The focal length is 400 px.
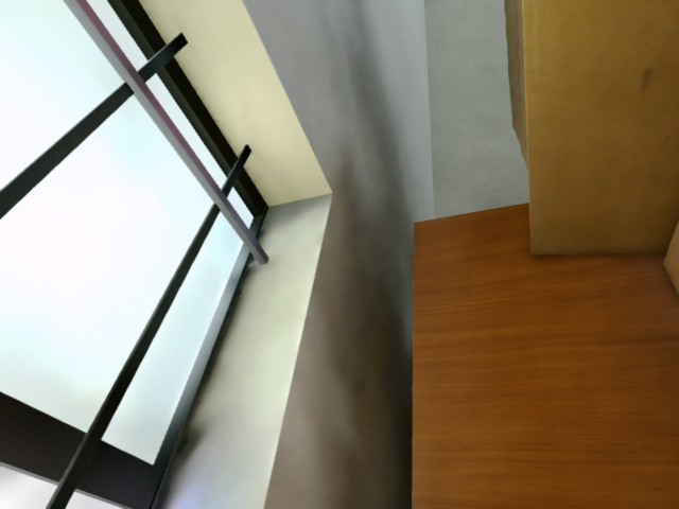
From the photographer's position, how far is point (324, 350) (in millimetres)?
503

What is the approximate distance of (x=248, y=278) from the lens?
0.56 m

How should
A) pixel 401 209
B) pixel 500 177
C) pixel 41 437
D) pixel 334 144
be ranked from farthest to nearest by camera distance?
pixel 500 177 > pixel 401 209 > pixel 334 144 > pixel 41 437

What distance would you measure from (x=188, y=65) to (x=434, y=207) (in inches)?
66.76

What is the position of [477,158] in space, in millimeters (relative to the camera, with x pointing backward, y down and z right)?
(-2196, -533, 768)

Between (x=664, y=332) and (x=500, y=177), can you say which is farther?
(x=500, y=177)

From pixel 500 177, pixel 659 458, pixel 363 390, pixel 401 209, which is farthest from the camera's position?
pixel 500 177

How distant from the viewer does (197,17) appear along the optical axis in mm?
459

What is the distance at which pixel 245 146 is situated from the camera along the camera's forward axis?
1.884 feet

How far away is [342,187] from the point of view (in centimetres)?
67.1

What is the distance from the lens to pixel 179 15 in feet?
1.51

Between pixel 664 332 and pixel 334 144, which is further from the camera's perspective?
pixel 334 144

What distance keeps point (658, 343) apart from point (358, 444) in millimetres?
391

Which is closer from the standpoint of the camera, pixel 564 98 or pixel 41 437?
pixel 41 437

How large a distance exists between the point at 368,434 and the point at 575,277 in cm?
37.6

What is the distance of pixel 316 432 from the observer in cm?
45.1

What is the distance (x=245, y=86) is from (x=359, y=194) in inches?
12.34

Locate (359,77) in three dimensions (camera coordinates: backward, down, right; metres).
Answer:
(-0.908, -0.405, 0.045)

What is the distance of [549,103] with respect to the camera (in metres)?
0.41

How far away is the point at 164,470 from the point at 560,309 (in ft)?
1.61

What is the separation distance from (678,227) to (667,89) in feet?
0.54

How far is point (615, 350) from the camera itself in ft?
1.48

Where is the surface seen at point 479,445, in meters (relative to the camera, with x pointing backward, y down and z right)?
(-0.435, 0.210, 0.153)
